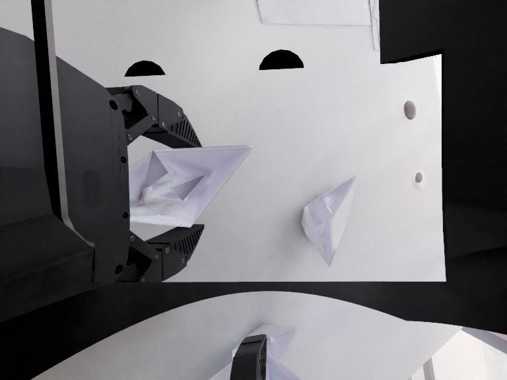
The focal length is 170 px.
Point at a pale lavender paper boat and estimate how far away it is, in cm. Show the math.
Position in the image: (159, 192)
Edge pixels: (190, 147), (194, 222)
Apparent size = √((194 − 190)² + (222 − 147)²) = 75 px
Real size ≈ 8.0 cm
Depth = focal length × real size ÷ apparent size = 170 × 8.0 ÷ 75 = 18.1 cm
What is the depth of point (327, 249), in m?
0.306
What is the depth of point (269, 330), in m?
0.287
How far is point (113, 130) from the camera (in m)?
0.068
